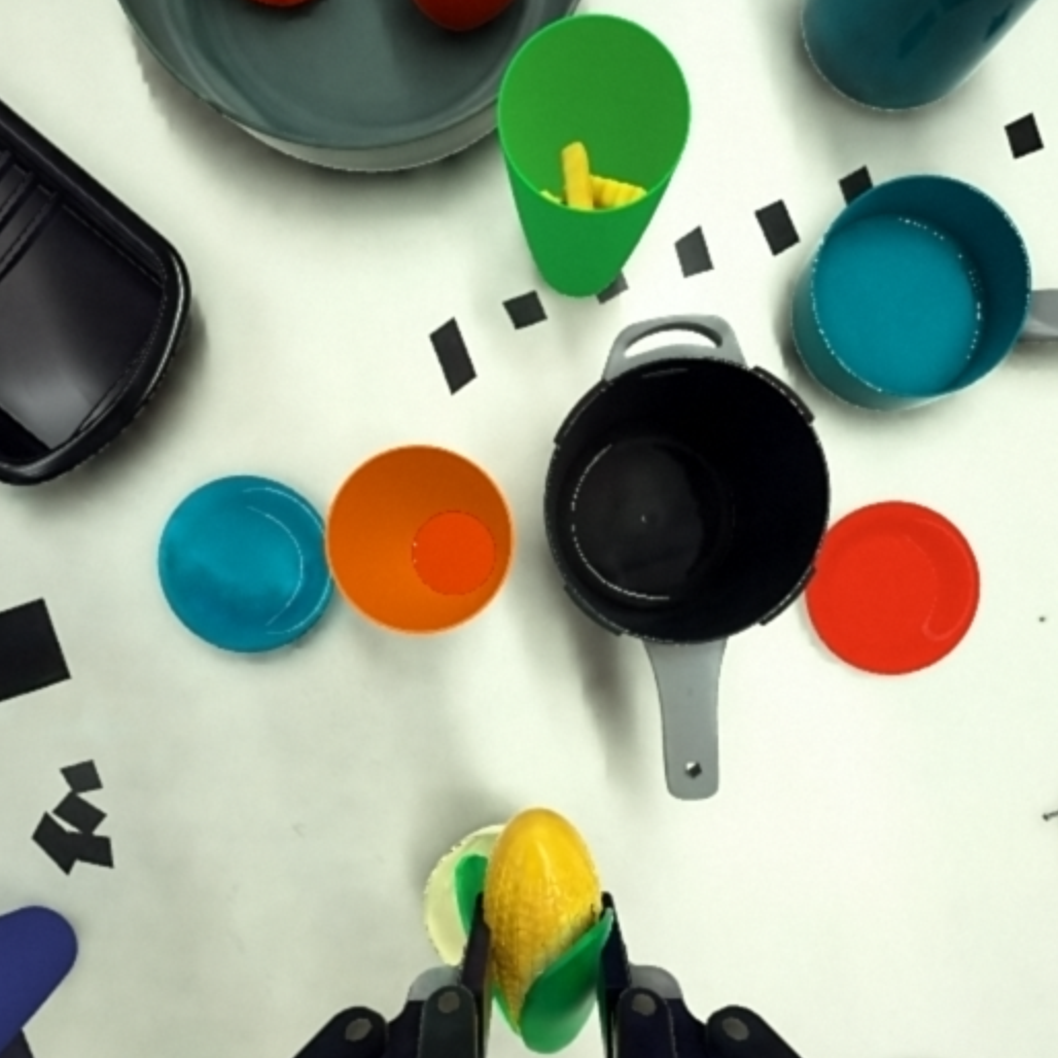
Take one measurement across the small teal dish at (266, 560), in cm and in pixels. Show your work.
Physical size ≈ 9.9 cm
Opposite edges: (228, 476), (260, 652)
Size in the image = √((260 - 228)² + (652 - 476)²) = 179 px
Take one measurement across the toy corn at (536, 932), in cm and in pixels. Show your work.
Physical size ≈ 3.3 cm
Opposite edges: (492, 952), (601, 905)
Size in the image = √((601 - 492)² + (952 - 905)²) = 119 px
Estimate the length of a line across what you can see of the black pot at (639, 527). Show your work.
Physical size ≈ 11.5 cm
Opposite edges: (545, 489), (794, 600)
Size in the image = √((794 - 545)² + (600 - 489)²) = 273 px
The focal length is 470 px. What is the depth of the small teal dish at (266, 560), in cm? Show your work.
Distance = focal length × physical size / size in the image = 470 × 9.9 / 179 = 26.0 cm
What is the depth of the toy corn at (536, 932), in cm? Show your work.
Distance = focal length × physical size / size in the image = 470 × 3.3 / 119 = 13.0 cm
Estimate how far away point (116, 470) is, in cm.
27.3
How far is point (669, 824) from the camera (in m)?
0.28
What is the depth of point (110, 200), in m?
0.24
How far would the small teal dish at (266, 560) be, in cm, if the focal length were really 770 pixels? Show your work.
Distance = focal length × physical size / size in the image = 770 × 9.9 / 179 = 42.6 cm
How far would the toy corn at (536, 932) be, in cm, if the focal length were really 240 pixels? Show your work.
Distance = focal length × physical size / size in the image = 240 × 3.3 / 119 = 6.7 cm
